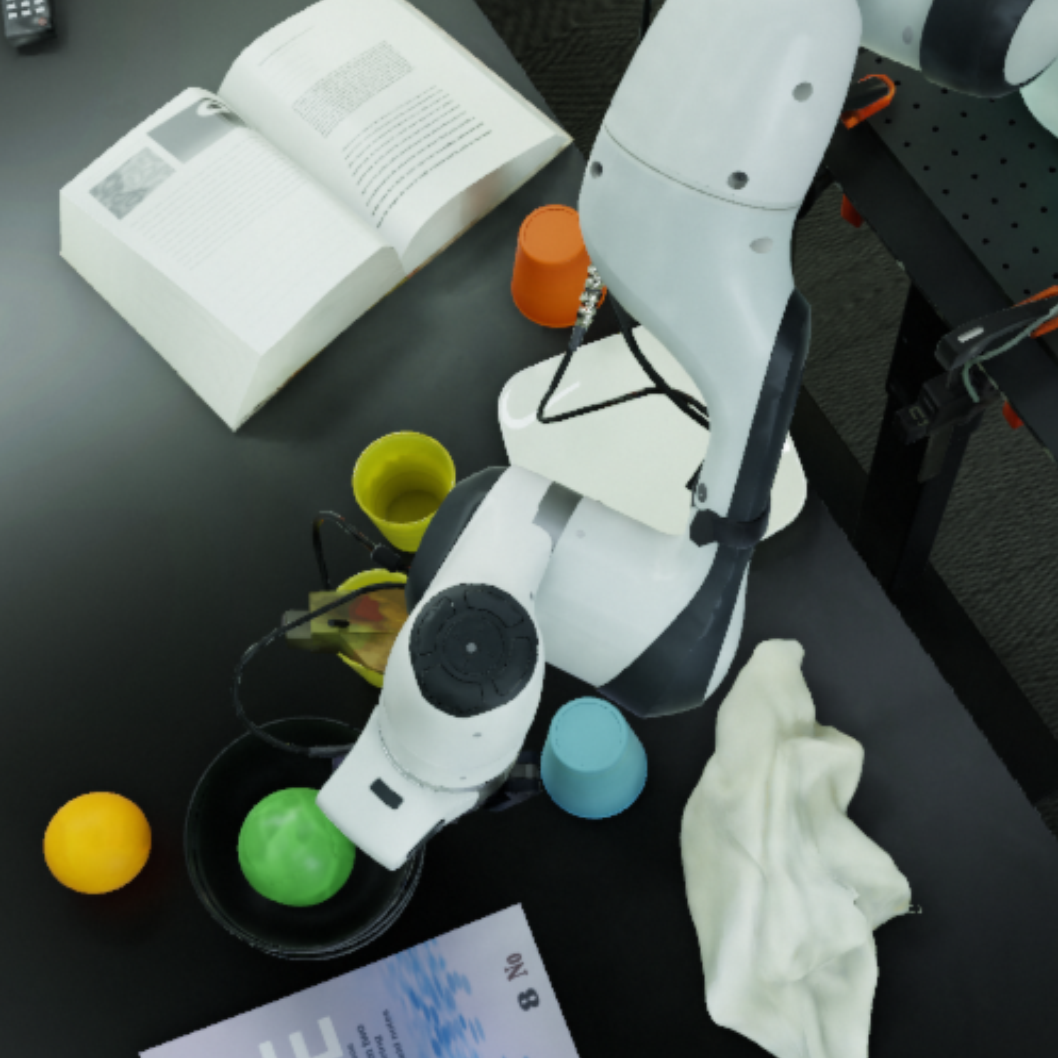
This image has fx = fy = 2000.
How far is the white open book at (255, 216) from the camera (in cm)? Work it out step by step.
Actual size ≈ 37.3 cm
Edges: (129, 325), (459, 43)
Apparent size = √((459 − 129)² + (325 − 43)²) = 434 px
Depth = focal length × actual size / apparent size = 2000 × 37.3 / 434 = 171.9 cm
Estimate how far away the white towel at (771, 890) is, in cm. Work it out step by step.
Actual size ≈ 14.4 cm
Edges: (690, 906), (896, 868)
Apparent size = √((896 − 690)² + (906 − 868)²) = 209 px
Depth = focal length × actual size / apparent size = 2000 × 14.4 / 209 = 137.8 cm
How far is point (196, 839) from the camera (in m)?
1.418
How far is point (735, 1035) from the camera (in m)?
1.380
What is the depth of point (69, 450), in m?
1.648
